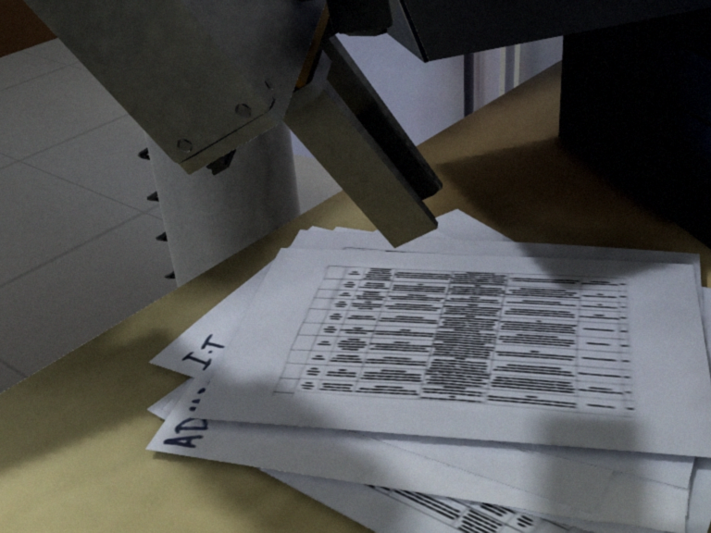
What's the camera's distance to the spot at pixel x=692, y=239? Looks like 0.790 metres.
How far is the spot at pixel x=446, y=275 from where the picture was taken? 0.744 metres.
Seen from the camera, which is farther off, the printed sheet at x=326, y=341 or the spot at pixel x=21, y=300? Farther: the spot at pixel x=21, y=300
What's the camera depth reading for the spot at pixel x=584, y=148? 0.934 metres from the camera.
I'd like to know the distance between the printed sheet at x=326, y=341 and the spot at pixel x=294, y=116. It comes to 0.316 metres.
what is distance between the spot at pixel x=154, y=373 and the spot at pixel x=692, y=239 Best guess: 0.448 metres.
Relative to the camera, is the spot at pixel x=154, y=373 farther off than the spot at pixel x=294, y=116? Yes
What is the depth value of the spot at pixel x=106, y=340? About 0.732 metres.
